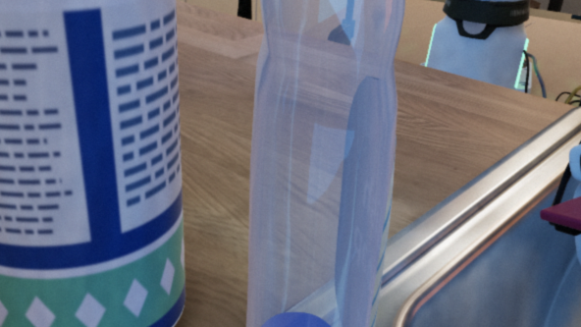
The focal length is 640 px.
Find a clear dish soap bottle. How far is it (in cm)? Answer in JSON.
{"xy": [305, 278], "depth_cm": 15.9}
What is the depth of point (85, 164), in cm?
23.5
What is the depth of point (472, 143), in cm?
53.3
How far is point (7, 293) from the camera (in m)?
0.261
